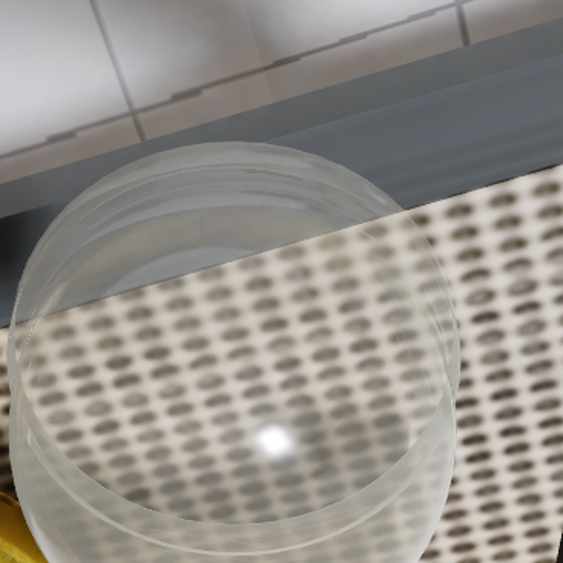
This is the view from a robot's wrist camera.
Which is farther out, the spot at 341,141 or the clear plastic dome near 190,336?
The spot at 341,141 is deeper.
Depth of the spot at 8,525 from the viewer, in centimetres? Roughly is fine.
15 cm, roughly.
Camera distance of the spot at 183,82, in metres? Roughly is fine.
I'd say 0.82 m.
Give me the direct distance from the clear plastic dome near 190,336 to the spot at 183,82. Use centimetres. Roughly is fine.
I'd say 75 cm.
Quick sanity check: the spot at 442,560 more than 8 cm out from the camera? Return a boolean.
true
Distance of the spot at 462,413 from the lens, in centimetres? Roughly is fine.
I'd say 16 cm.
